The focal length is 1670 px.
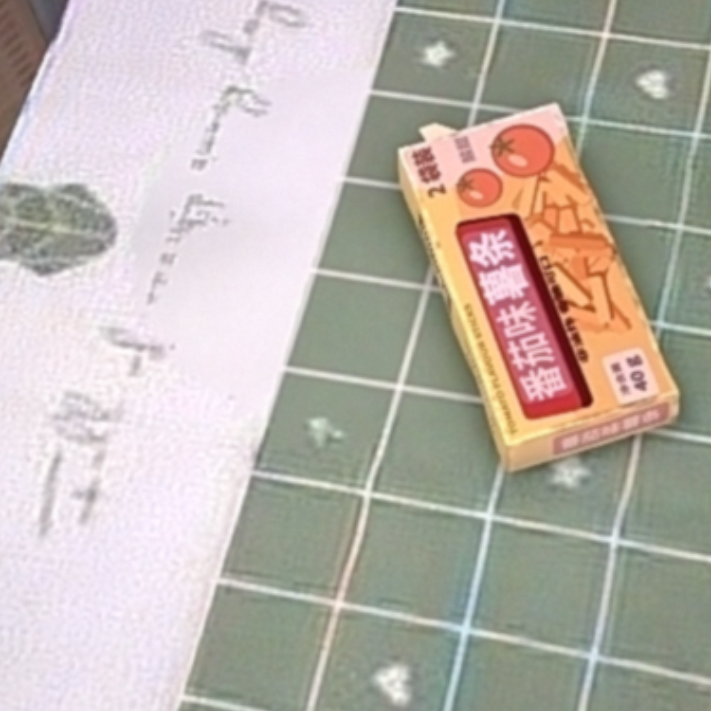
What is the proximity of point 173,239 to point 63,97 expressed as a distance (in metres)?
0.098

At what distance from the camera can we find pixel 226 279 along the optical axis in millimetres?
713

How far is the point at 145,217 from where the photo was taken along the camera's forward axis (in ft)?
2.404

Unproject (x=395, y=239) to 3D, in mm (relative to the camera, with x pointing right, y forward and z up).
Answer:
(17, 714, 49)

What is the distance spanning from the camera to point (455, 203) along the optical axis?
0.690 m

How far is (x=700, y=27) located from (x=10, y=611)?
1.291 feet

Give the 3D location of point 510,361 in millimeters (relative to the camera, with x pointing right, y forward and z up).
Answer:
(60, 652, -2)

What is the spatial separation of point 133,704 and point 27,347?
16.7cm

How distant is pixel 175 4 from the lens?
2.593ft

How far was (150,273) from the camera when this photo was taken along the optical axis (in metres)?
0.718

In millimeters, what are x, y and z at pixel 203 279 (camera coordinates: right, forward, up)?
(-65, 714, 32)

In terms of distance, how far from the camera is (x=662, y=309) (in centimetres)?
68.5

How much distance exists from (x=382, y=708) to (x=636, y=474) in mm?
135

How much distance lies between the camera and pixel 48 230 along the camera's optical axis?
734 millimetres

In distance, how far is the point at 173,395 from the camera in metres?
0.688

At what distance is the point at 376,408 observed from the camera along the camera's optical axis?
676 millimetres
